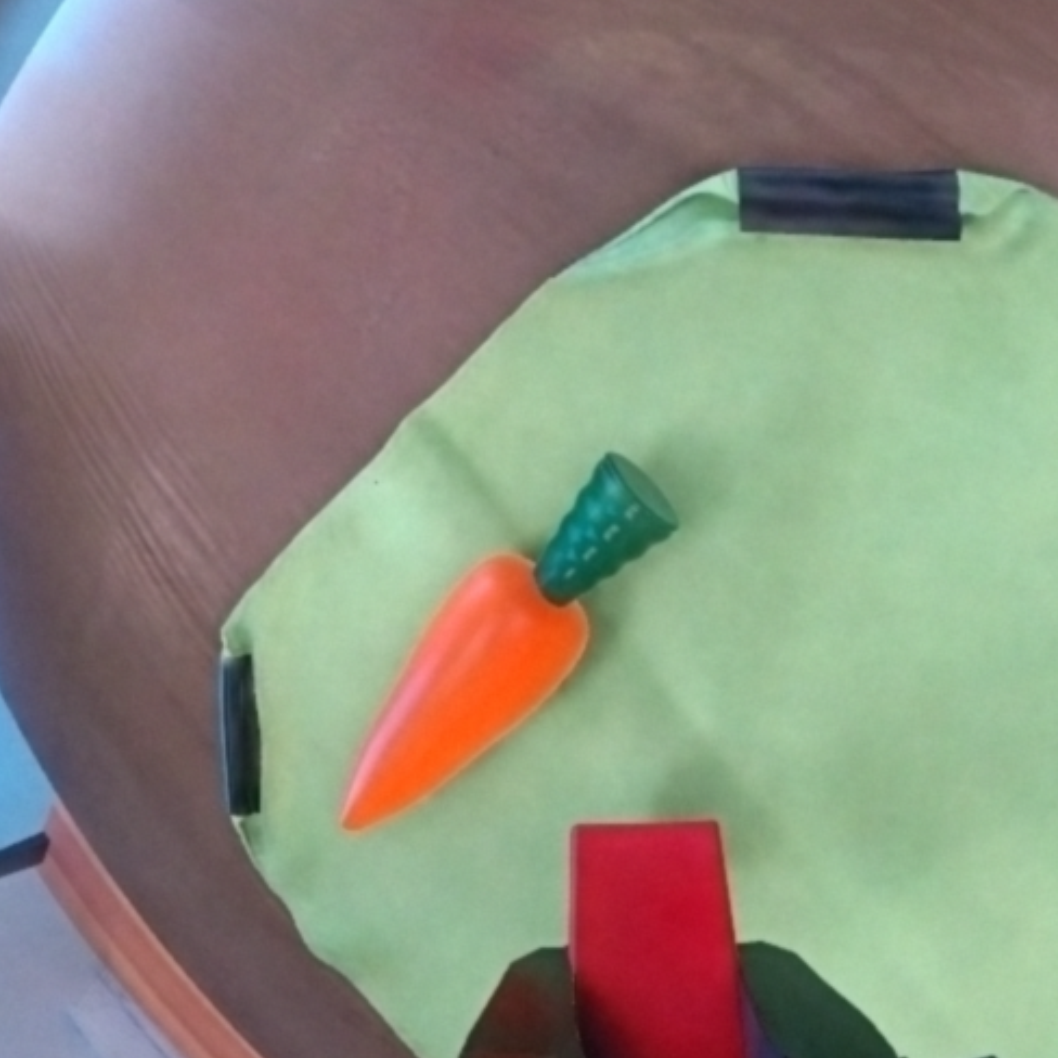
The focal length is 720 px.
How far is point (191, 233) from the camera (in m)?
0.203
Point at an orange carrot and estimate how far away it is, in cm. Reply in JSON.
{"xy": [514, 601], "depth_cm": 14.1}
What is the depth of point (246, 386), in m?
0.195
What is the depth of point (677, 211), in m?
0.154
